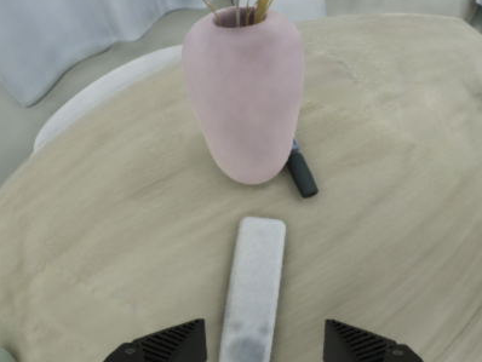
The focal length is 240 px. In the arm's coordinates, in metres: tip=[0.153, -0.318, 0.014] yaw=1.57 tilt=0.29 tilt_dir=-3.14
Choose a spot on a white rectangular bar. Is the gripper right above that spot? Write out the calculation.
White rectangular bar: at (246, 274)
Going straight down, the gripper lands at: (265, 329)
Gap right in the picture ≈ -0.015 m
Gap up in the picture ≈ 0.044 m
Picture right, in the arm's axes = (cos(yaw), sin(yaw)) = (cos(1.57), sin(1.57)) = (0.001, 1.000)
Picture up, in the arm's axes = (-sin(yaw), cos(yaw)) = (-1.000, 0.001)
Move = gap right · picture right + gap up · picture up = -0.015 · (0.001, 1.000) + 0.044 · (-1.000, 0.001) = (-0.044, -0.015) m
Goal = tip + move = (0.153, -0.318) + (-0.044, -0.015) = (0.109, -0.333) m
Length of the move = √((-0.044)² + (-0.015)²) = 0.046 m
Lined up (within 0.02 m)? 0.046 ≥ 0.02, so no
